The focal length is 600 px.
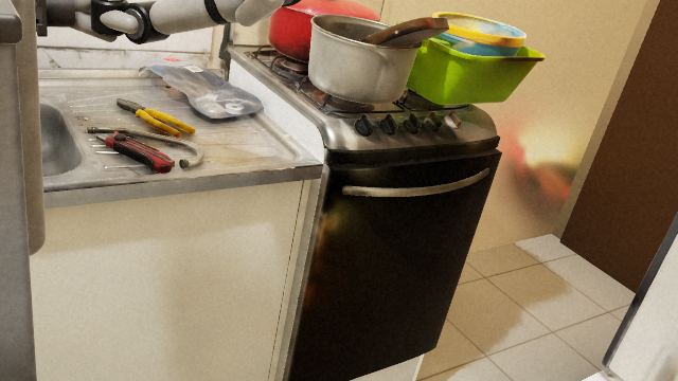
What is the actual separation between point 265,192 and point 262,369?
490mm

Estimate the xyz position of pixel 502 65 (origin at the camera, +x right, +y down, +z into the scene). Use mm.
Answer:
(353, -270, 1290)

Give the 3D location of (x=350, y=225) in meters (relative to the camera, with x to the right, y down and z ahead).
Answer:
(0.023, 0.075, 1.264)

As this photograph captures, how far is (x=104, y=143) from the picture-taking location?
1100mm

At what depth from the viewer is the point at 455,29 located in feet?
4.187

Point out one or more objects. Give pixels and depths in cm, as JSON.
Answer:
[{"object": "curved metal spout pipe", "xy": [111, 130], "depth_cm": 113.1}, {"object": "grey pot", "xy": [382, 82], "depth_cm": 120.3}, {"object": "brown wooden utensil", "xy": [404, 32], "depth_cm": 112.1}, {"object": "clear plastic bag", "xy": [198, 85], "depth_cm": 139.6}, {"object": "yellow handled pliers", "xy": [128, 104], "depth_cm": 125.4}]

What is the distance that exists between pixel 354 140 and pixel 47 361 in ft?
2.293

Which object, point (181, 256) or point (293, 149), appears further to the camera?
point (293, 149)

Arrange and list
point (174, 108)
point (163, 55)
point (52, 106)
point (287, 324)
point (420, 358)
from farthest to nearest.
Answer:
point (420, 358) → point (163, 55) → point (287, 324) → point (174, 108) → point (52, 106)

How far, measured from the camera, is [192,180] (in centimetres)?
103.2

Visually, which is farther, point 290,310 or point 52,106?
point 290,310

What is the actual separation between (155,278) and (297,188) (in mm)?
319

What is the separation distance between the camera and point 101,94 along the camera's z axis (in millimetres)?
1303

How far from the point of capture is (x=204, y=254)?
1151mm

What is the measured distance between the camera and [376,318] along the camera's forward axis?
147.2cm

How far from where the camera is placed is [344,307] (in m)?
1.386

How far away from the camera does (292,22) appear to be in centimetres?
137.4

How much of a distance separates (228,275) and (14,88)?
83.4 centimetres
